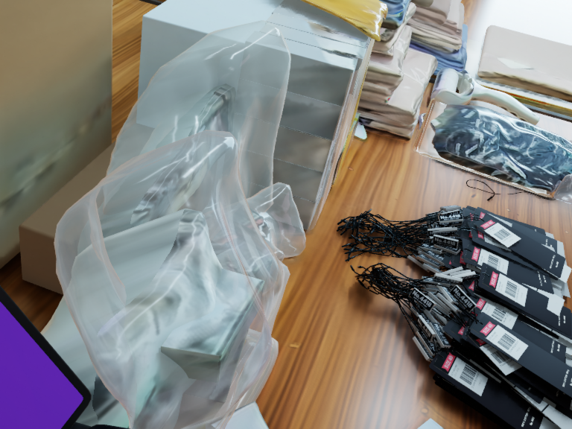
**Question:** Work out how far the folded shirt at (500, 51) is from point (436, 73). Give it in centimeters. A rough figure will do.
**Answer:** 21 centimeters.

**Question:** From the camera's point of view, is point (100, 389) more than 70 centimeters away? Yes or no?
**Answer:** No.

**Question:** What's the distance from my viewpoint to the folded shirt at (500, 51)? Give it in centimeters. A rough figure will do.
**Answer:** 132 centimeters.

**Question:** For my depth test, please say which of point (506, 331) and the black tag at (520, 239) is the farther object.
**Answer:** The black tag at (520, 239).

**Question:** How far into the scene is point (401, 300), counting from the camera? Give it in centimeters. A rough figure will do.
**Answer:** 70 centimeters.

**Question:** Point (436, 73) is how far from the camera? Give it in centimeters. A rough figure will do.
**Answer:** 121 centimeters.

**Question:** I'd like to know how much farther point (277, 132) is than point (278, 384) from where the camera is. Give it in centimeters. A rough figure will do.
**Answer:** 13 centimeters.

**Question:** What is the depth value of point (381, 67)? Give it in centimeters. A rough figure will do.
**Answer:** 96 centimeters.

